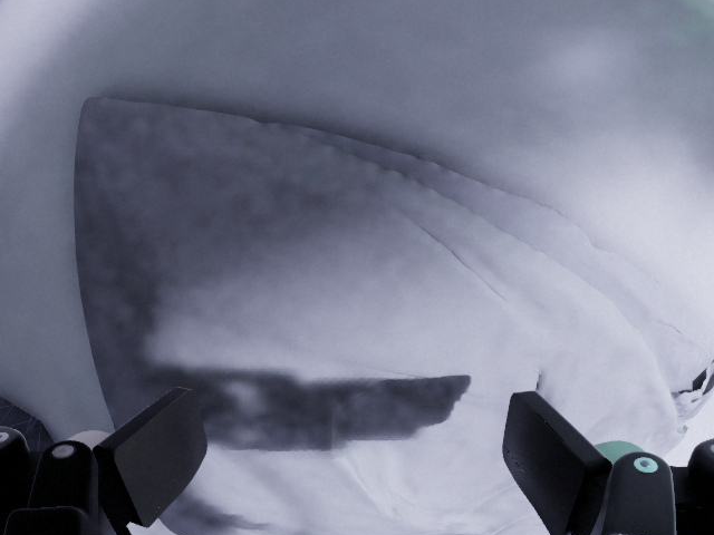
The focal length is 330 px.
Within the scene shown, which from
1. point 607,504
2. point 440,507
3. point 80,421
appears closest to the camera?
point 607,504

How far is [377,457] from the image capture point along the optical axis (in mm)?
114

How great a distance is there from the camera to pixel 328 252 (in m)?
0.08

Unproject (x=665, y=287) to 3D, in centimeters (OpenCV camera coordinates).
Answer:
(14.0, 0.7, 10.2)

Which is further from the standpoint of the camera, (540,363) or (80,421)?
(80,421)

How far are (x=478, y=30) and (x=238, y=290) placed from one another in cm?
10.5

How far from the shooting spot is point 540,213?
0.09 m

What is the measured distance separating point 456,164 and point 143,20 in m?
0.12

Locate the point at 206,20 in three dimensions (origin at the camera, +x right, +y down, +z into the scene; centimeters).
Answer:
(-5.0, -8.1, 7.8)

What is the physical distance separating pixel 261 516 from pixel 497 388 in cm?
14.1

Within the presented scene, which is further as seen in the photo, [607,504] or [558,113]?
[558,113]

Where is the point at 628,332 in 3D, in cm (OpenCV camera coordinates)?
(9.6, 2.2, 8.6)

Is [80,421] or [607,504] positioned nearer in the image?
[607,504]

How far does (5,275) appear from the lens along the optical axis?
0.382ft

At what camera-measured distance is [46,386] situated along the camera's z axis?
0.15 metres

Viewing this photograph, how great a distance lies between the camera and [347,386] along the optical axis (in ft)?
0.32

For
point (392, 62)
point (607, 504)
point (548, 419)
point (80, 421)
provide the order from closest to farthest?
point (607, 504) → point (548, 419) → point (392, 62) → point (80, 421)

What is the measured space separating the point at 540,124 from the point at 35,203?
0.697ft

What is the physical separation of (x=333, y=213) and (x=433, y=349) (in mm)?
47

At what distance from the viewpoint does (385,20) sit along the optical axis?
7.8 centimetres

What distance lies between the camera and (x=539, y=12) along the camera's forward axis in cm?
7.2

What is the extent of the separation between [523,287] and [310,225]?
6.0 centimetres

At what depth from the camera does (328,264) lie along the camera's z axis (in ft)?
0.27
